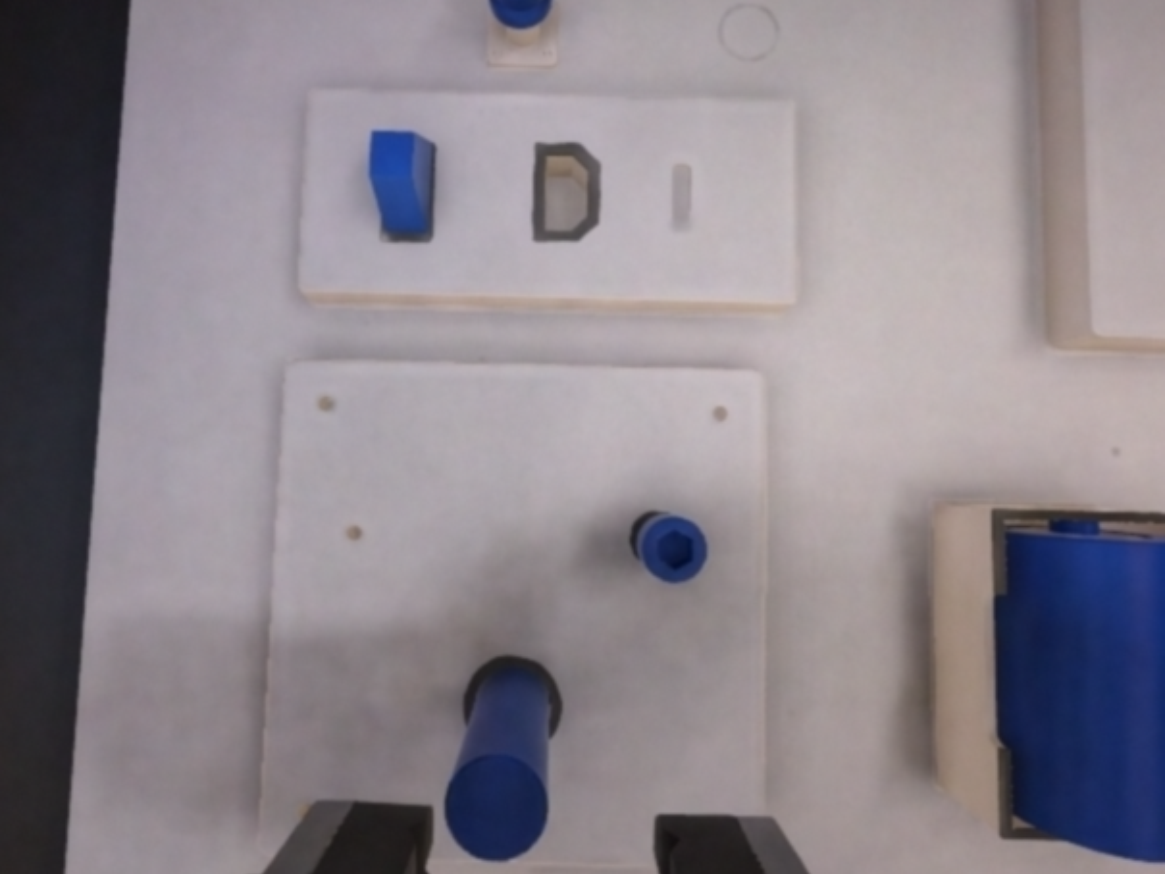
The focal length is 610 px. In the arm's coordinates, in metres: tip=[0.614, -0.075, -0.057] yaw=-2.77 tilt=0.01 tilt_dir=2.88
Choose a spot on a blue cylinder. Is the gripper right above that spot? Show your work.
Blue cylinder: pixel (507, 715)
Where the gripper would land: (543, 797)
Gap right in the picture ≈ -0.007 m
Gap up in the picture ≈ 0.007 m
Picture right, in the arm's axes = (cos(yaw), sin(yaw)) = (cos(-2.77), sin(-2.77)) = (-0.932, -0.363)
Picture up, in the arm's axes = (-sin(yaw), cos(yaw)) = (0.363, -0.932)
Move = gap right × picture right + gap up × picture up = -0.007 × (-0.932, -0.363) + 0.007 × (0.363, -0.932) = (0.009, -0.004) m
Target = tip + move = (0.614, -0.075) + (0.009, -0.004) = (0.623, -0.079) m
Distance to move = √(0.009² + (-0.004)²) = 0.010 m
Lined up (within 0.02 m)? 0.010 < 0.02, so yes
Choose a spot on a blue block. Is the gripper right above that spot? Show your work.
Blue block: pixel (401, 164)
Where the gripper would land: (543, 797)
Gap right in the picture ≈ -0.033 m
Gap up in the picture ≈ 0.114 m
Picture right, in the arm's axes = (cos(yaw), sin(yaw)) = (cos(-2.77), sin(-2.77)) = (-0.932, -0.363)
Picture up, in the arm's axes = (-sin(yaw), cos(yaw)) = (0.363, -0.932)
Move = gap right × picture right + gap up × picture up = -0.033 × (-0.932, -0.363) + 0.114 × (0.363, -0.932) = (0.072, -0.094) m
Target = tip + move = (0.614, -0.075) + (0.072, -0.094) = (0.686, -0.169) m
Distance to move = √(0.072² + (-0.094)²) = 0.118 m
Lined up (within 0.02 m)? 0.118 ≥ 0.02, so no
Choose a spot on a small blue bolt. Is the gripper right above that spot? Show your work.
Small blue bolt: pixel (671, 541)
Where the gripper would land: (543, 797)
Gap right in the picture ≈ 0.025 m
Gap up in the picture ≈ 0.036 m
Picture right, in the arm's axes = (cos(yaw), sin(yaw)) = (cos(-2.77), sin(-2.77)) = (-0.932, -0.363)
Picture up, in the arm's axes = (-sin(yaw), cos(yaw)) = (0.363, -0.932)
Move = gap right × picture right + gap up × picture up = 0.025 × (-0.932, -0.363) + 0.036 × (0.363, -0.932) = (-0.010, -0.043) m
Target = tip + move = (0.614, -0.075) + (-0.010, -0.043) = (0.604, -0.118) m
Distance to move = √((-0.010)² + (-0.043)²) = 0.044 m
Lined up (within 0.02 m)? 0.044 ≥ 0.02, so no
